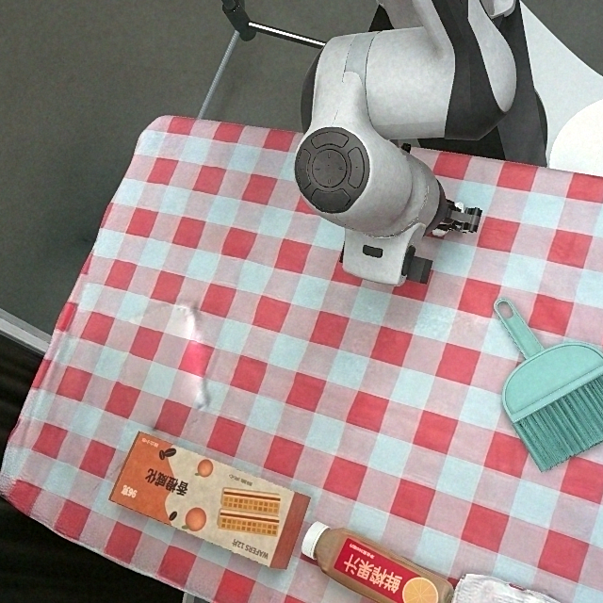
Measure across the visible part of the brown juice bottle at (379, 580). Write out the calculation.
Physical size ≈ 5.3 cm
Edges: (370, 599), (393, 552)
Size in pixels = √((393 - 370)² + (599 - 552)²) = 52 px
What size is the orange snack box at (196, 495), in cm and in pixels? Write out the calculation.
Physical size ≈ 22.6 cm
Edges: (122, 467), (298, 535)
Size in pixels = √((298 - 122)² + (535 - 467)²) = 189 px
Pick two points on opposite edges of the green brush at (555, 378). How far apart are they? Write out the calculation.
Physical size ≈ 18.6 cm
Edges: (505, 297), (596, 444)
Size in pixels = √((596 - 505)² + (444 - 297)²) = 173 px
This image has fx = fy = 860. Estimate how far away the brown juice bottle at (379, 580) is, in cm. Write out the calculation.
Distance = focal length · physical size / size in pixels = 860 · 5.3 / 52 = 87.7 cm
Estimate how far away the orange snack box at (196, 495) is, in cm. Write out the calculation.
Distance = focal length · physical size / size in pixels = 860 · 22.6 / 189 = 102.8 cm
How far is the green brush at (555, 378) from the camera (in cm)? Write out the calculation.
Distance = focal length · physical size / size in pixels = 860 · 18.6 / 173 = 92.5 cm
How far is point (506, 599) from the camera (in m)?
0.85
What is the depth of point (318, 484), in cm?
97.7
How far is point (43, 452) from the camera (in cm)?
113.0
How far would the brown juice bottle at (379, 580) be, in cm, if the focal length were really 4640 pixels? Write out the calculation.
Distance = focal length · physical size / size in pixels = 4640 · 5.3 / 52 = 472.9 cm
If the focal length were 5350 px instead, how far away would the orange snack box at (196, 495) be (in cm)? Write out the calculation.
Distance = focal length · physical size / size in pixels = 5350 · 22.6 / 189 = 639.7 cm
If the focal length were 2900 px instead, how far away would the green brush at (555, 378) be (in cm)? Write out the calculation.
Distance = focal length · physical size / size in pixels = 2900 · 18.6 / 173 = 311.8 cm
